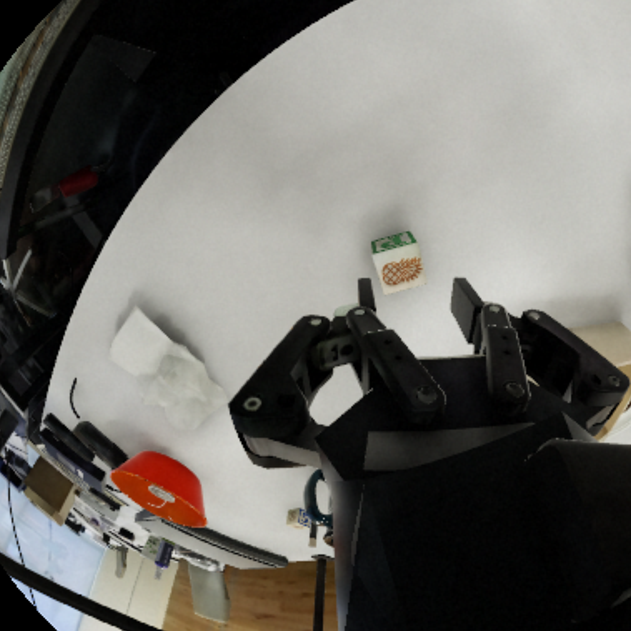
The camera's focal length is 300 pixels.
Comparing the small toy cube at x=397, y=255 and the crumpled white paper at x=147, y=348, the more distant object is the crumpled white paper.
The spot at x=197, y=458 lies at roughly 385 millimetres from the camera.
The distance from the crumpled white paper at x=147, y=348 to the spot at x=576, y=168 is 407 millimetres.
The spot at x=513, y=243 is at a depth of 184 millimetres.
